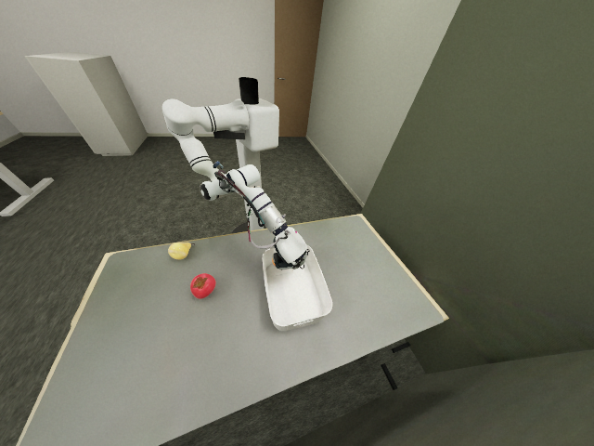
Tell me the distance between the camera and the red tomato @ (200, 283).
59.4 cm

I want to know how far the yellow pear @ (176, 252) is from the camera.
67.7 cm

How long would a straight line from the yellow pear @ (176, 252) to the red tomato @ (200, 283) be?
18.4 cm

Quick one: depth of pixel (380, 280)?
74.4 cm

